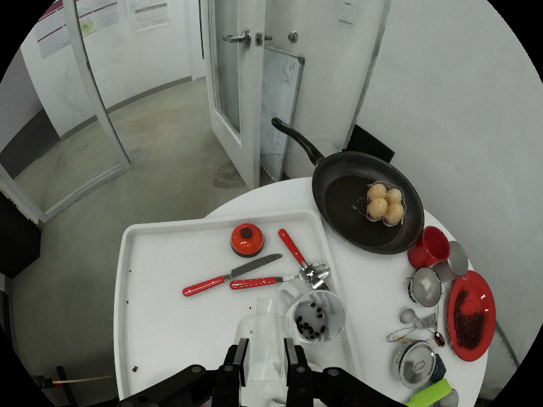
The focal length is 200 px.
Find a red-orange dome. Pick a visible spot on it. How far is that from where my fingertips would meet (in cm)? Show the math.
Where the fingertips would meet: pixel (266, 346), depth ≈ 13.2 cm
Red-orange dome: pixel (241, 242), depth ≈ 37.7 cm
Ahead = object depth - fingertip depth = 37.7 - 13.2 = 24.5 cm
Right of the fingertips ≈ -5.3 cm
Down from the fingertips ≈ -3.7 cm
Total distance = √(ahead² + right² + down²) = √(24.5² + (-5.3)² + (-3.7)²) = 25.3 cm
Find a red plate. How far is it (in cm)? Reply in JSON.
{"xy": [479, 302], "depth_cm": 31.6}
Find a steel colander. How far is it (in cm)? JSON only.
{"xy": [424, 282], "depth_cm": 36.2}
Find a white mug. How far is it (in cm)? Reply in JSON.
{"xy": [302, 304], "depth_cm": 34.2}
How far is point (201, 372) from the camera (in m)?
0.082
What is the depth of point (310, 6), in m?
0.561
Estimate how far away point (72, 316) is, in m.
0.743
